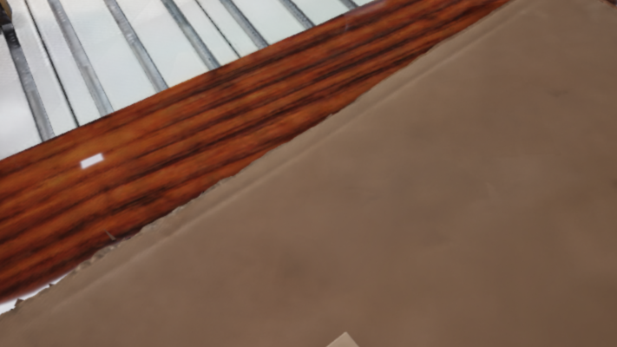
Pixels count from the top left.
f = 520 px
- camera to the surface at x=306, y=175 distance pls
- approximately 30.2 centimeters
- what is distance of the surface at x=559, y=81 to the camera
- approximately 33.5 centimeters
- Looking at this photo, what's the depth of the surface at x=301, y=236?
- approximately 27.6 centimeters
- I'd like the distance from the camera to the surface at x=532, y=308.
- approximately 24.8 centimeters
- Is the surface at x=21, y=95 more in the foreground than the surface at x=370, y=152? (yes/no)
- no
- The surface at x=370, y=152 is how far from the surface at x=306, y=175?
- approximately 4.0 centimeters
